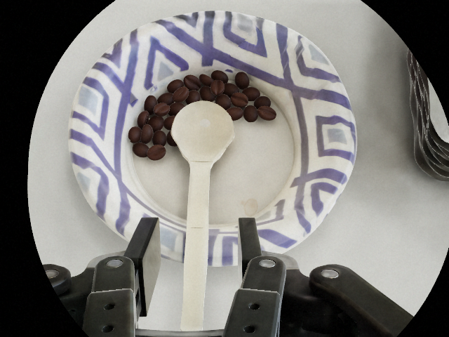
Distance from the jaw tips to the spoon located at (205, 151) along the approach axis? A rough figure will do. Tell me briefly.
That'd be 9 centimetres.
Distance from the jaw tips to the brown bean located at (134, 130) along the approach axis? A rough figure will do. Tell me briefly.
That'd be 9 centimetres.
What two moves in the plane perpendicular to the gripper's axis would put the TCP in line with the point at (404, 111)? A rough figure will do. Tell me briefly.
Go 12 centimetres right and 3 centimetres up.
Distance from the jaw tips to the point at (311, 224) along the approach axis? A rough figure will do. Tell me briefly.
That'd be 3 centimetres.
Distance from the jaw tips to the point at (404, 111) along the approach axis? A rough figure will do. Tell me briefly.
That'd be 12 centimetres.
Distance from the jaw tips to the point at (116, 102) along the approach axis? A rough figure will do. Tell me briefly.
That'd be 9 centimetres.
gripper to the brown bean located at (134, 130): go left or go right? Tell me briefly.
left
